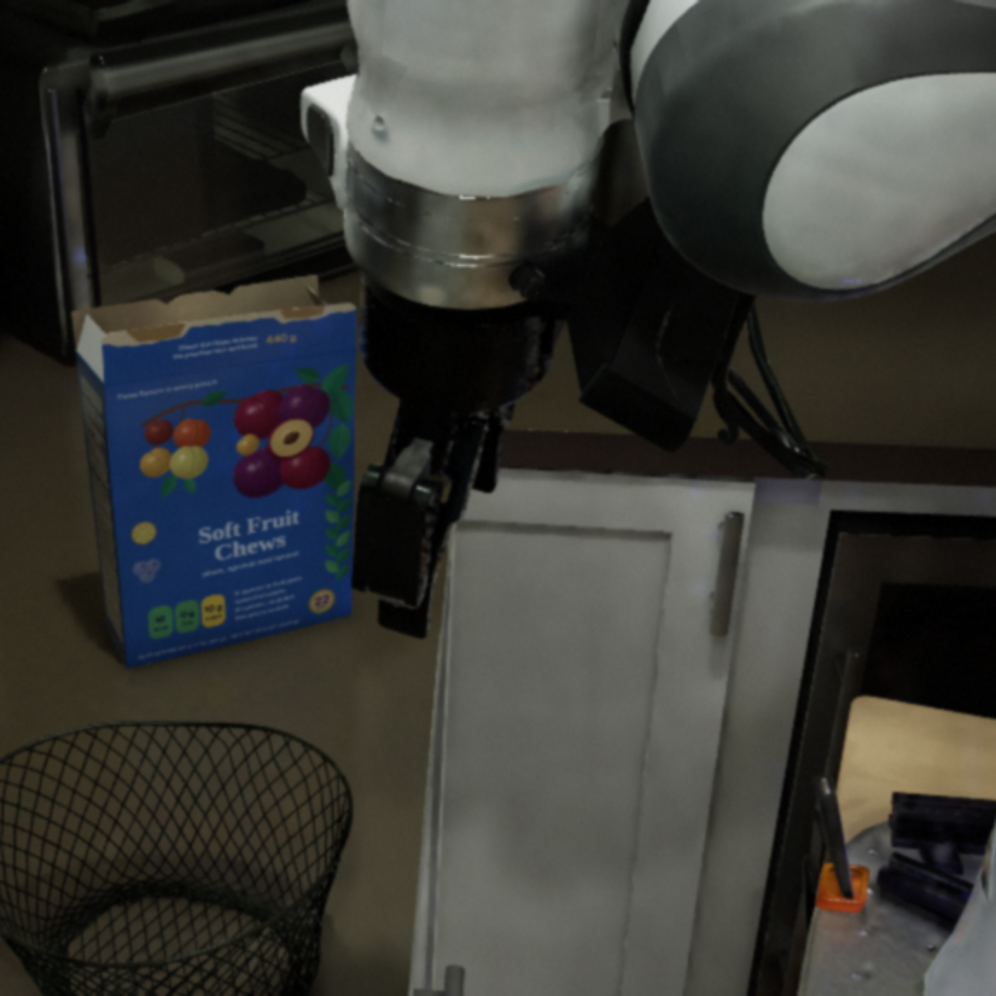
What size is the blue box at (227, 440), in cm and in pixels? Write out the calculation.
Actual span ≈ 24.7 cm
Edge pixels: (210, 290), (250, 639)
Span in pixels = √((250 - 210)² + (639 - 290)²) = 351 px
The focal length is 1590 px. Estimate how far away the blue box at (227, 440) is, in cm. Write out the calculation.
Depth = focal length · actual span / span in pixels = 1590 · 24.7 / 351 = 111.9 cm
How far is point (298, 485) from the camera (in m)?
1.076
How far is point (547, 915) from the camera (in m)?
1.714
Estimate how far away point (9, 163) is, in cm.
145.6
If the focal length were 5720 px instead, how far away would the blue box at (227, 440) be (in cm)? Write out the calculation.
Depth = focal length · actual span / span in pixels = 5720 · 24.7 / 351 = 402.5 cm
